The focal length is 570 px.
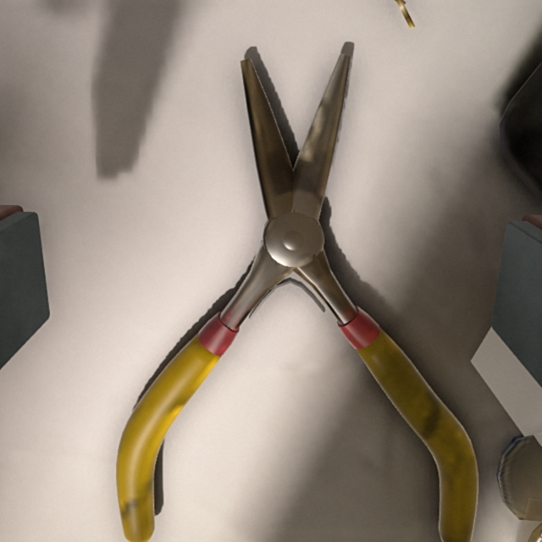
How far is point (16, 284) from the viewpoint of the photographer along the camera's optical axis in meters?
0.088

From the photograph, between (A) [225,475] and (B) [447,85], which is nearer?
(B) [447,85]

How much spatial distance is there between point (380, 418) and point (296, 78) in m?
0.085

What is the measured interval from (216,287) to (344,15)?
6.5 centimetres

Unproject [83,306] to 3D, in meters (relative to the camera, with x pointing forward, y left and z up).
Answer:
(0.137, 0.045, -0.009)

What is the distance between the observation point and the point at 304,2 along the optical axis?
0.117 meters

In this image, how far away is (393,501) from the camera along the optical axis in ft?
0.499

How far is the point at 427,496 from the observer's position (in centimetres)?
15.2

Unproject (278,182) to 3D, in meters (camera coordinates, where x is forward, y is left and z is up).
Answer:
(0.120, -0.002, 0.019)

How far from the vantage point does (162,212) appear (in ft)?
0.425

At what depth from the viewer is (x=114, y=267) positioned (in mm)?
134

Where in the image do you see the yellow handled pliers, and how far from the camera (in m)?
[297,197], 0.121 m

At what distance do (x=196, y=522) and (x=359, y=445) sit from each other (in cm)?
4.9

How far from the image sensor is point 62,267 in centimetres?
13.4

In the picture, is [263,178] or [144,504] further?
[144,504]

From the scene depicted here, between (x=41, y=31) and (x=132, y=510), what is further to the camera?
(x=132, y=510)

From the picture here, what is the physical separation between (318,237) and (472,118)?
42 millimetres

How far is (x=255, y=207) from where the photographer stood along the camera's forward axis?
12.9 cm
